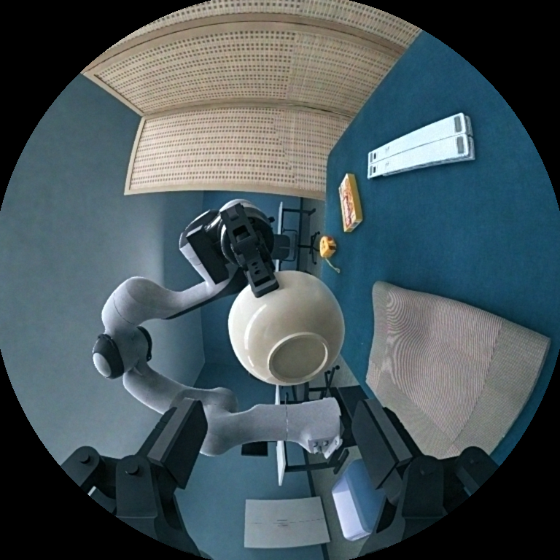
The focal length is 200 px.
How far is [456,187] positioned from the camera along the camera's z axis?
15.8cm

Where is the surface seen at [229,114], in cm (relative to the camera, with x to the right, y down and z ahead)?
(-24.4, -79.6, 70.3)

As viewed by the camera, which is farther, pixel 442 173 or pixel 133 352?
pixel 133 352

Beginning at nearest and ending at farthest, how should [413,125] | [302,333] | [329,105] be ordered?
1. [302,333]
2. [413,125]
3. [329,105]

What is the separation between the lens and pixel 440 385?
0.546ft

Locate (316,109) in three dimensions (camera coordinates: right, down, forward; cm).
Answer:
(17.9, -82.7, 70.4)

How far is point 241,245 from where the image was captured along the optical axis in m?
0.179

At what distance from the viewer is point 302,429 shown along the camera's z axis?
40.6 centimetres

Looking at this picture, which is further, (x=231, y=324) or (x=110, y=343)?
(x=110, y=343)

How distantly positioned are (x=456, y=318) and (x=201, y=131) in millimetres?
1091

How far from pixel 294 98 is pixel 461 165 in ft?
2.884

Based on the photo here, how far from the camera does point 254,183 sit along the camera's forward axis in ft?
2.548

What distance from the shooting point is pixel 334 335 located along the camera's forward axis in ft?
0.506

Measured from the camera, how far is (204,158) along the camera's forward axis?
74.1cm

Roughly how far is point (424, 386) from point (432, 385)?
0.66 inches

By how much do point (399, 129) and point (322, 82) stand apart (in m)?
0.583

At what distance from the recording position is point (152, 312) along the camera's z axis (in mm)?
382
